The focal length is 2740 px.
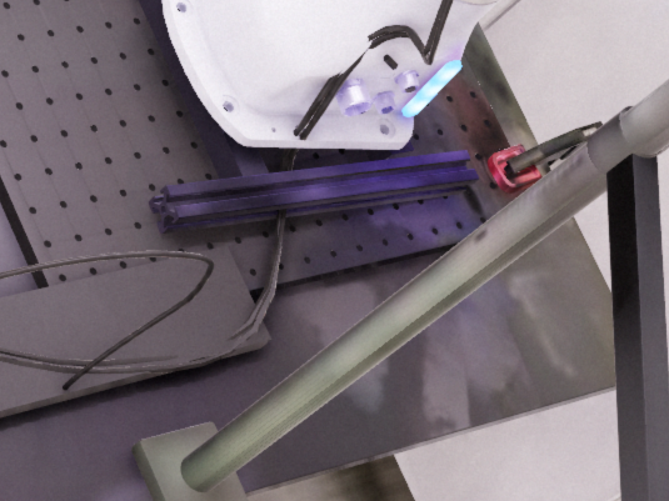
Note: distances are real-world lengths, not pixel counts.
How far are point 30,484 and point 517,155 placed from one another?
0.527 m

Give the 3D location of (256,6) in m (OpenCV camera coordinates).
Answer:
(-0.053, -0.167, 1.880)

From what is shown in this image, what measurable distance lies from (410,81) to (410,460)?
91.9 centimetres

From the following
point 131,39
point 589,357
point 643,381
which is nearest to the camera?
point 643,381

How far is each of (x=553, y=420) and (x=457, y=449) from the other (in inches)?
5.57

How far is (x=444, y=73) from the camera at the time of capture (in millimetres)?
1934

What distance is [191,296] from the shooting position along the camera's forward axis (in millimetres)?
1686

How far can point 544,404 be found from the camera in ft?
6.616

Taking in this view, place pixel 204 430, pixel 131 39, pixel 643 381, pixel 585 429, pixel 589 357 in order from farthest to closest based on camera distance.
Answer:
pixel 585 429
pixel 589 357
pixel 131 39
pixel 204 430
pixel 643 381

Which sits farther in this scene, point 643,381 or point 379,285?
point 379,285

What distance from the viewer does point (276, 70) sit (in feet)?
6.162

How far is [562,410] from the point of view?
260.6cm

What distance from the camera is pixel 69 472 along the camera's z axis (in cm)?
175.3

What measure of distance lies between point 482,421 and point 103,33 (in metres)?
0.388

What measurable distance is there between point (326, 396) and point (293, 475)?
0.189m

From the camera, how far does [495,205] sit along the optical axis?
2067mm

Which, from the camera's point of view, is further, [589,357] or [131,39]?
[589,357]

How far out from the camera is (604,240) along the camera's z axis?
2.530 m

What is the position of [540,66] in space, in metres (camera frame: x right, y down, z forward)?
(0.192, -0.171, 2.555)

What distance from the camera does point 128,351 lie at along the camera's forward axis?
1805 mm

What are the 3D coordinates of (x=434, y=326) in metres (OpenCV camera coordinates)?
(0.073, 0.055, 1.991)

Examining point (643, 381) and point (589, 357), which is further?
point (589, 357)

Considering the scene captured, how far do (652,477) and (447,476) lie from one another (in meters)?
1.389
